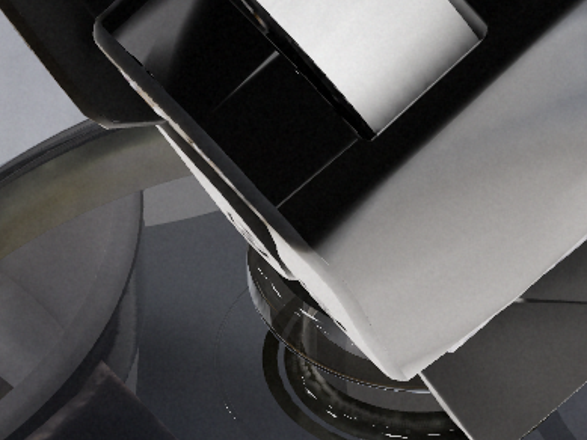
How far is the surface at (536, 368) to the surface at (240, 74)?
approx. 100 mm
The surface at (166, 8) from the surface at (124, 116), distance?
approx. 42 mm
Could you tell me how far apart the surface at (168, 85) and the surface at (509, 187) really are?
approx. 30 mm
